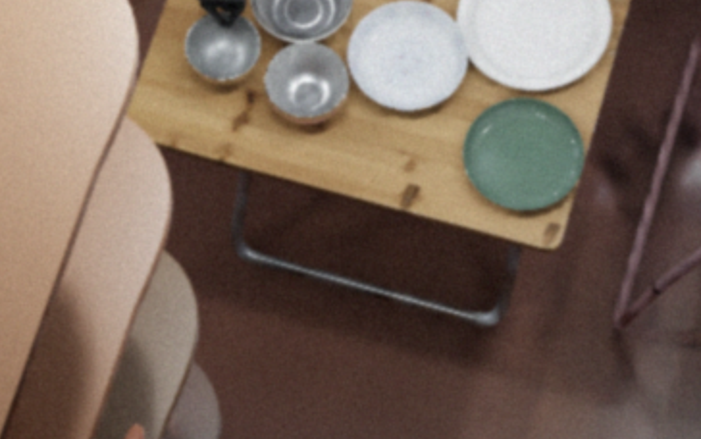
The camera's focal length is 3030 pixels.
Q: What distance separates the small metal bowl at pixel (218, 54) from the camera? In cm, please. No need to be exact. Don't use digits.
A: Four hundred fifty-six centimetres.
Q: Depth to the green plate at pixel (532, 162), please. In cm, please. No need to be exact. Don't use digits.
A: Four hundred forty-nine centimetres.
Q: How far does the camera sit from the large white plate at pixel (540, 24)? In cm, please. No need to be exact. Don't use digits.
A: Four hundred fifty-eight centimetres.
